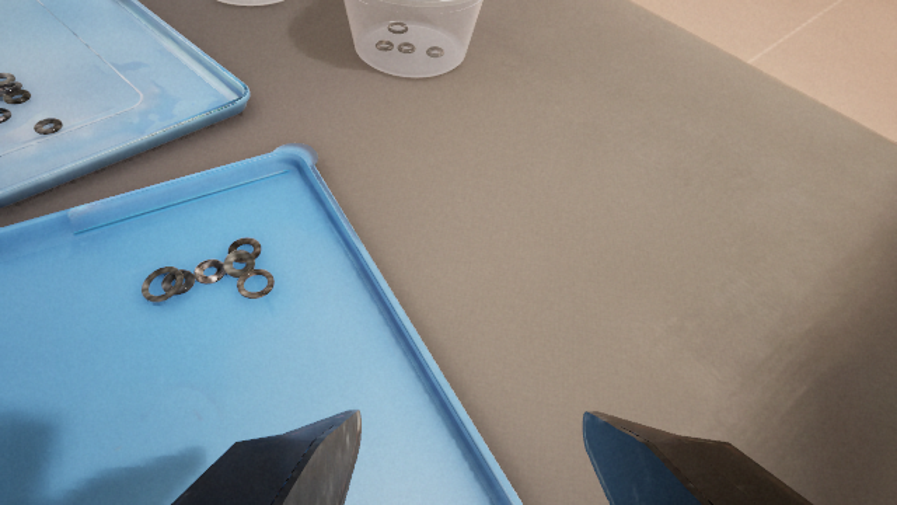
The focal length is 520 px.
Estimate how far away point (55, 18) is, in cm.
39.1
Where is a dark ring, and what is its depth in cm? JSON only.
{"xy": [238, 286], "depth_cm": 24.9}
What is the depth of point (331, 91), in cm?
36.8
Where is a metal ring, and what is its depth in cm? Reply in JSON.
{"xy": [180, 281], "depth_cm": 24.3}
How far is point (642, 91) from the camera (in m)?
0.406
